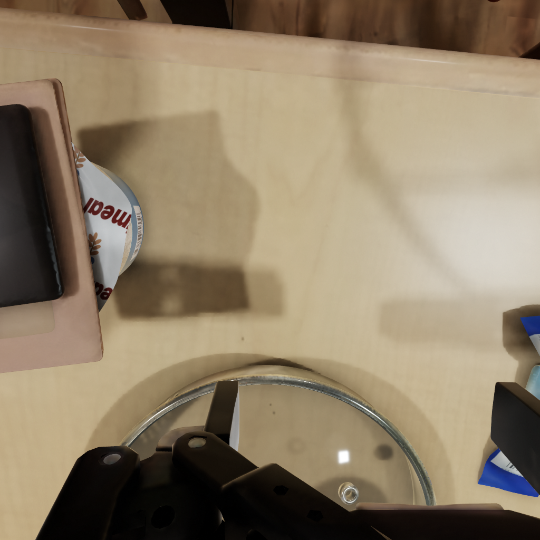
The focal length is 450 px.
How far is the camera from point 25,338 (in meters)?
0.180

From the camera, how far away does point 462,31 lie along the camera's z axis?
3.205ft

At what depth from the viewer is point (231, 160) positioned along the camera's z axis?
0.261 metres

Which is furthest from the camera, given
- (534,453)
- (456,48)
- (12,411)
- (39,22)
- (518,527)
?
(456,48)

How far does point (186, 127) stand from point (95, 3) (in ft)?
3.003

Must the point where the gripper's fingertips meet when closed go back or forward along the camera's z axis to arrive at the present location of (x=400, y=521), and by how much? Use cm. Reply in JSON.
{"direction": "back", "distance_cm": 8.0}

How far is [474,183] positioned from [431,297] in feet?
0.238

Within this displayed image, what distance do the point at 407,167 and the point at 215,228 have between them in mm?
118

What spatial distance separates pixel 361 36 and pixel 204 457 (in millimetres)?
1057

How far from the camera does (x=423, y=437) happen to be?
11.38 inches

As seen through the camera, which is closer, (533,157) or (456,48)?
(533,157)

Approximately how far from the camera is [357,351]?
280mm

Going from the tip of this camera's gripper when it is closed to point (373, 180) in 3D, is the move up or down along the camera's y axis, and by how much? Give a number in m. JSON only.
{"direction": "up", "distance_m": 0.098}

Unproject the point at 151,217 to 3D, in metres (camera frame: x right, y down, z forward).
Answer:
(-0.070, -0.031, 0.265)

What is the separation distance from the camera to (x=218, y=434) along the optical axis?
11.6 centimetres

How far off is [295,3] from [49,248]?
0.984 metres

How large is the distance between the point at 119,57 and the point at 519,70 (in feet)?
0.748

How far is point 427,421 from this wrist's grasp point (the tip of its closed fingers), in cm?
14.9

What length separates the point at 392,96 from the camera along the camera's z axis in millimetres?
257

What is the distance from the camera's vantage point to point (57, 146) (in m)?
0.175

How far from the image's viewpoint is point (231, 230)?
0.877 feet

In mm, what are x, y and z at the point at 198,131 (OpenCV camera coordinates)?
(-41, -80, 258)

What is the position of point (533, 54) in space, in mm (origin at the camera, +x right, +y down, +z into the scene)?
(244, -200, 413)

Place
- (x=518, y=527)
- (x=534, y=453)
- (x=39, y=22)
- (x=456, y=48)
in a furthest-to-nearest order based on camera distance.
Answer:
(x=456, y=48) > (x=39, y=22) > (x=534, y=453) > (x=518, y=527)

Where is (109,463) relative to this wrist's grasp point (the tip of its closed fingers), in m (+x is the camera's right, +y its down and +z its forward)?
(-0.068, -0.002, -0.067)

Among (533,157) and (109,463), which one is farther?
(533,157)

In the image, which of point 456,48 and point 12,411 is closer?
point 12,411
